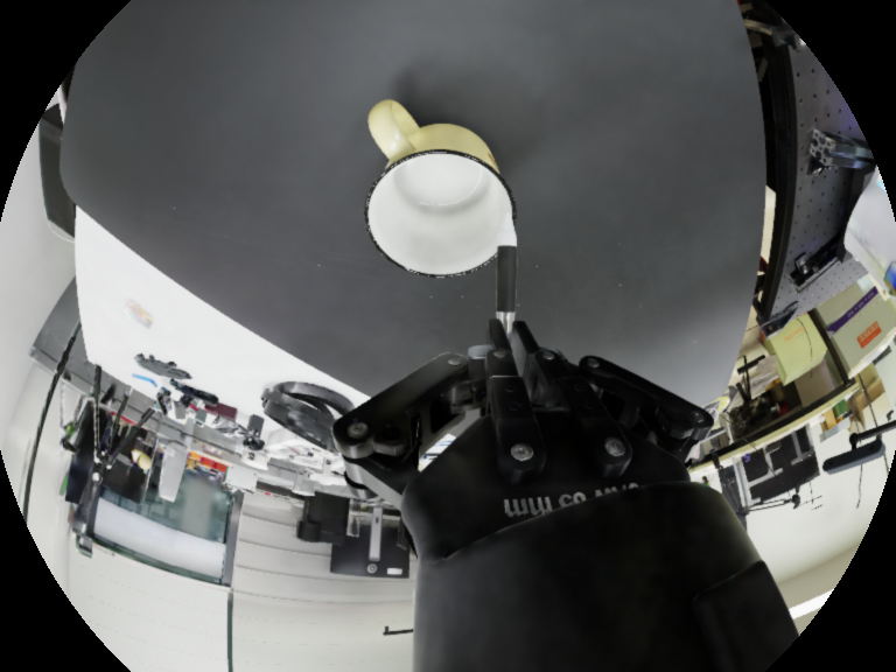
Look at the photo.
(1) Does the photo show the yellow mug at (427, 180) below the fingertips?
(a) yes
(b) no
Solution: (b)
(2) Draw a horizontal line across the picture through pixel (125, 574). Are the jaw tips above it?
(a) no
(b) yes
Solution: (b)
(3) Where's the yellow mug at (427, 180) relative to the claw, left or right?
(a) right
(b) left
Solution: (b)
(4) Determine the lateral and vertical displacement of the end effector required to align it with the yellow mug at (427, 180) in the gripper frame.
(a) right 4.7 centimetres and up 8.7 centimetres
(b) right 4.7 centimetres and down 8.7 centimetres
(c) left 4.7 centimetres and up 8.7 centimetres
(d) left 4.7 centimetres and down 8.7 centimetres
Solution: (c)
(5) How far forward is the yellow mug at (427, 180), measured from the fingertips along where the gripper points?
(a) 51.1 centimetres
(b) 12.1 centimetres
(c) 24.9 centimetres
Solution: (b)
